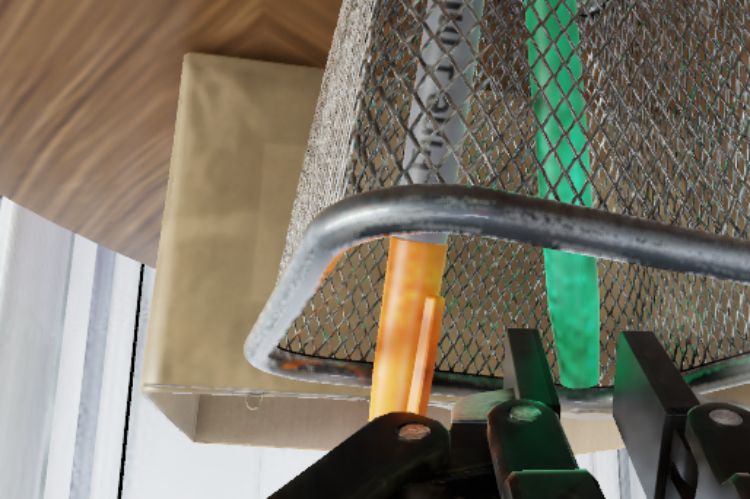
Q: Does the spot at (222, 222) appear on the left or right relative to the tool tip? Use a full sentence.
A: Relative to the gripper, the spot at (222, 222) is on the left.
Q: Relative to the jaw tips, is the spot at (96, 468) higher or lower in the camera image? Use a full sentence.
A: In the camera image, the spot at (96, 468) appears lower than the jaw tips.
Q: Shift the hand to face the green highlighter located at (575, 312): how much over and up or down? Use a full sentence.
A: The gripper is lined up with the green highlighter located at (575, 312) once it moves 0.001 metres to the right and 0.011 metres up.
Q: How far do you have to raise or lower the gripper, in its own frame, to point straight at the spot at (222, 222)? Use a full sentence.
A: For the arm to point straight at the spot at (222, 222), its up/down shift in the end effector's frame is 0.017 metres up.
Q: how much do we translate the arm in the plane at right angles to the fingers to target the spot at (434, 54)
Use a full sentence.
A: The gripper is lined up with the spot at (434, 54) once it moves 0.033 metres to the left and 0.067 metres up.
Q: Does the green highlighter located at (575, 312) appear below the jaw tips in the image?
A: No.
